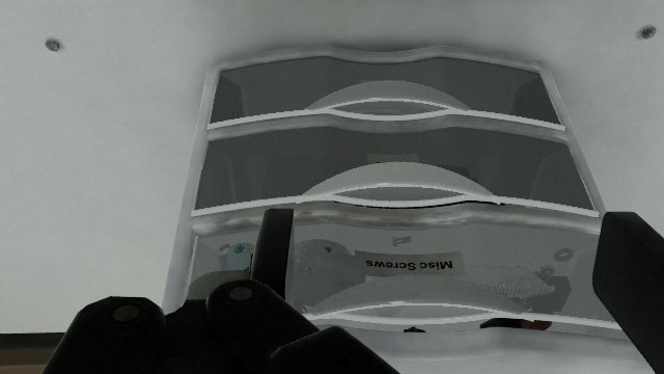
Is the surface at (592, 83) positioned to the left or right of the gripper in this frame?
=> Confirmed: right.
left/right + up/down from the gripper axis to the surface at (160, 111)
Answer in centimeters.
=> Move 11.8 cm to the left and 2.5 cm down.
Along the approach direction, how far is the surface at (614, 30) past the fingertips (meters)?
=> Roughly 0.185 m ahead of the tips.
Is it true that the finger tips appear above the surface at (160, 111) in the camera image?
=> No.
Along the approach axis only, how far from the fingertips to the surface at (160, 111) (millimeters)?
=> 204 mm.
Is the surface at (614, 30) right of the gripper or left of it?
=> Going by the photo, right.
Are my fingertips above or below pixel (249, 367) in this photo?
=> The fingertips appear above pixel (249, 367) in the photo.
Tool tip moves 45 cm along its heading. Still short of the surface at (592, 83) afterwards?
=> no
